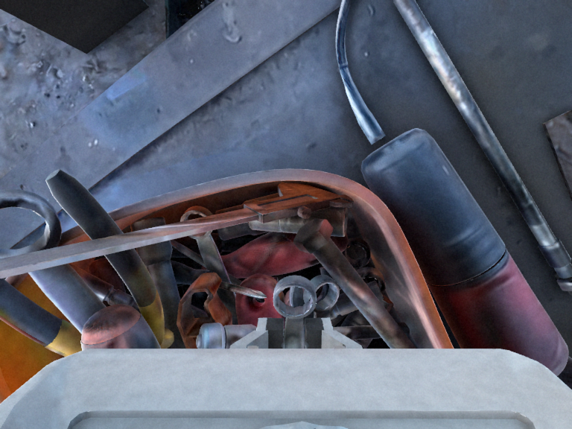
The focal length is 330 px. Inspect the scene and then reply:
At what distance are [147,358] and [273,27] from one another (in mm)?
238

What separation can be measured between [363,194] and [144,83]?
0.198m

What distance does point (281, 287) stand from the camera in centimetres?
18.1

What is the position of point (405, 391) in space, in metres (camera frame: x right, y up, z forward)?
(0.042, -0.062, 0.118)

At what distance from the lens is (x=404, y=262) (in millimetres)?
185

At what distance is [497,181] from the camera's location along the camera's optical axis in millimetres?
277

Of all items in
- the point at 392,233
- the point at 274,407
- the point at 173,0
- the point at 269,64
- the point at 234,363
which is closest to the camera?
the point at 274,407

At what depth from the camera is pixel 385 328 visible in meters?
0.229

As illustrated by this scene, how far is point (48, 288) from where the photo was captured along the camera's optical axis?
0.180 meters

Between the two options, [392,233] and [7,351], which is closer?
[392,233]

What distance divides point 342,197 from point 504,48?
183mm

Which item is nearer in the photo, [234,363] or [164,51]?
[234,363]

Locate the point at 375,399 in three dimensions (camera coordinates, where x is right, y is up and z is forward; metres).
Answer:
(0.031, -0.063, 0.114)

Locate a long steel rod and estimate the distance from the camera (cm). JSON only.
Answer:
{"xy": [442, 60], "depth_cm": 25.1}

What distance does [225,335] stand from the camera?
0.206 meters

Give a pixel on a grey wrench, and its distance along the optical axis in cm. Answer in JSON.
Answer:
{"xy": [291, 315], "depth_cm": 18.8}

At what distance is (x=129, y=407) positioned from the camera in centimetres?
11.0

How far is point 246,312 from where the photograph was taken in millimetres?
234

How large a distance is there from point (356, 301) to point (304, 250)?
0.171 feet
